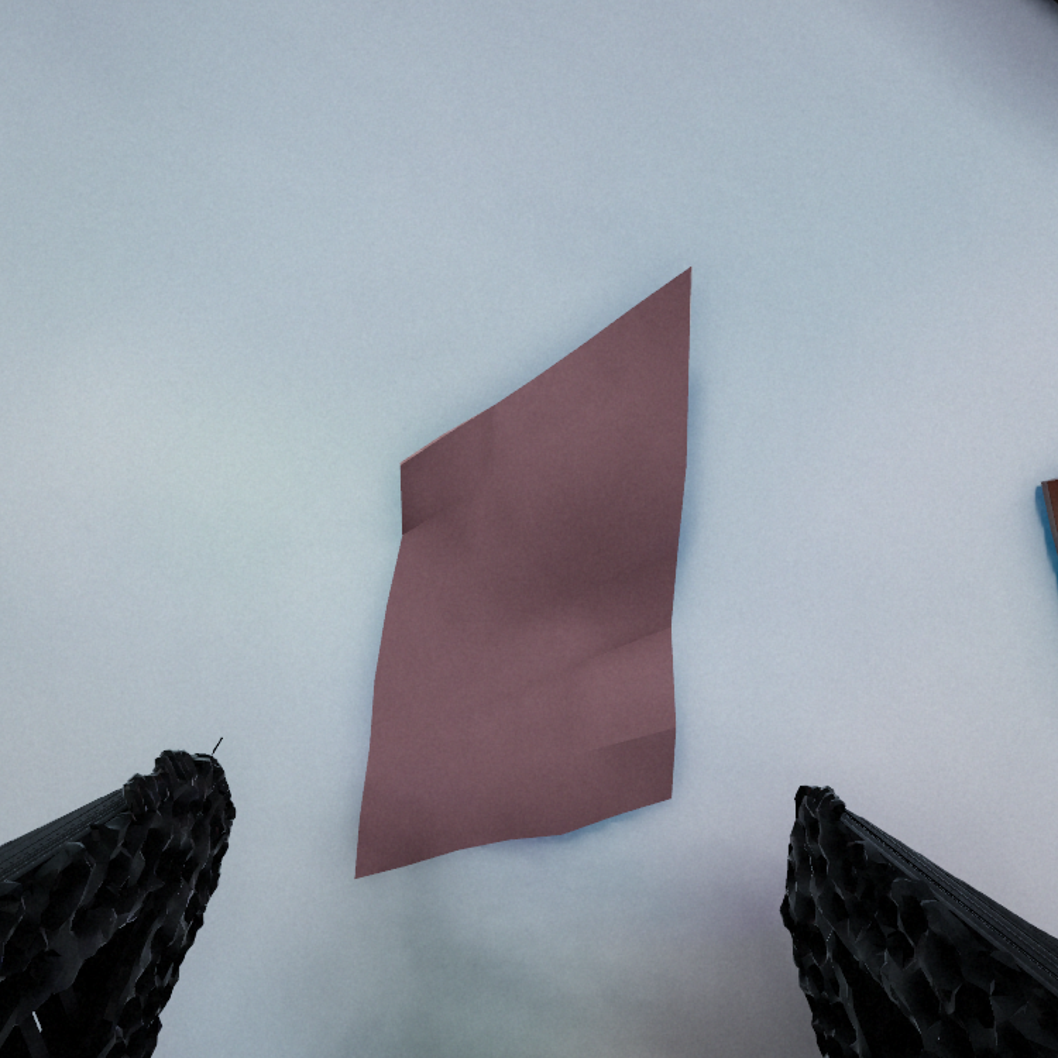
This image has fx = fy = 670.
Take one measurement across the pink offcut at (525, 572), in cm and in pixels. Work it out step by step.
Real size ≈ 6.2 cm
Edges: (395, 567), (675, 578)
Size in pixels = √((675 - 395)² + (578 - 567)²) = 280 px
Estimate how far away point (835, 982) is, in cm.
8.0
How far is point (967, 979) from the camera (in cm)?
5.7
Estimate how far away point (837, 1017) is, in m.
0.078
